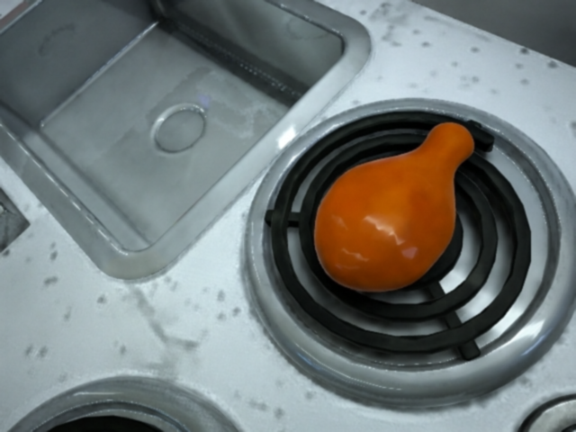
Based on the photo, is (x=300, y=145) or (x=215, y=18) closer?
(x=300, y=145)

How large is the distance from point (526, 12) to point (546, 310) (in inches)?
38.12

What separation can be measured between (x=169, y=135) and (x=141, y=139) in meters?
0.02

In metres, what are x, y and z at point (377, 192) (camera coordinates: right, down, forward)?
(0.030, -0.008, 0.164)

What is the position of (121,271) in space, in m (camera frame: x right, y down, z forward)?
(-0.077, 0.026, 0.230)

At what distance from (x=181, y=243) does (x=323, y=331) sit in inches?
3.21

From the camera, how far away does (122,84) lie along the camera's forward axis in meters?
0.39

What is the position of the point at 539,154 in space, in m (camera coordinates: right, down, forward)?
(0.100, -0.024, 0.195)

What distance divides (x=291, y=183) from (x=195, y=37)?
0.24 metres

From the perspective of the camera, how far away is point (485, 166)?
0.19m

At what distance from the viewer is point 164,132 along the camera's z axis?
1.188 feet

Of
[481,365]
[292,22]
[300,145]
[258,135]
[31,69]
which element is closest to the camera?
[481,365]

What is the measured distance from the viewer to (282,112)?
1.118ft

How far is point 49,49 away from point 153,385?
0.955ft

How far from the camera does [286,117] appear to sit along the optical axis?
0.809 feet

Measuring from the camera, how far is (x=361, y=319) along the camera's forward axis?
18.7 cm

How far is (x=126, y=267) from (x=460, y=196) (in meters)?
0.15

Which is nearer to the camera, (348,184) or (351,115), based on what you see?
(348,184)

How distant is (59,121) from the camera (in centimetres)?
39.1

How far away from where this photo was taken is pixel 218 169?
332mm

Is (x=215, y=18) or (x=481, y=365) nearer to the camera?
(x=481, y=365)

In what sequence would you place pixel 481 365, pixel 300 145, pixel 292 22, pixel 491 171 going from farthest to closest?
pixel 292 22 > pixel 300 145 > pixel 491 171 > pixel 481 365

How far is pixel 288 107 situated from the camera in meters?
0.34
